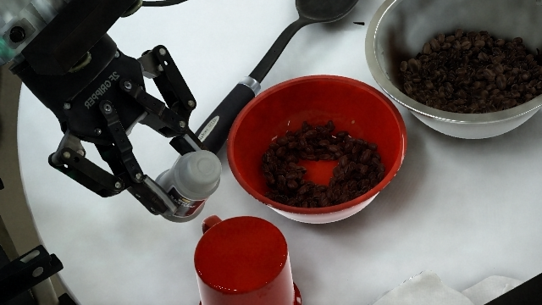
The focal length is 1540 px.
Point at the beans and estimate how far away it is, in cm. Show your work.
Location: (495, 70)
Opposite edges: (480, 52), (502, 91)
Apparent size = √((502 − 480)² + (91 − 52)²) = 45 px
Actual size ≈ 4.5 cm
Depth = focal length × actual size ÷ apparent size = 1540 × 4.5 ÷ 45 = 154.0 cm
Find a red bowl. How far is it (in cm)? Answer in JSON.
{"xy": [289, 102], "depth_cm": 144.2}
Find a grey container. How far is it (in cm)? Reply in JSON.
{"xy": [191, 184], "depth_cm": 119.8}
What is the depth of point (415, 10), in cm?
148.1
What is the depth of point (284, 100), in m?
1.440
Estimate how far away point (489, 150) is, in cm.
142.9
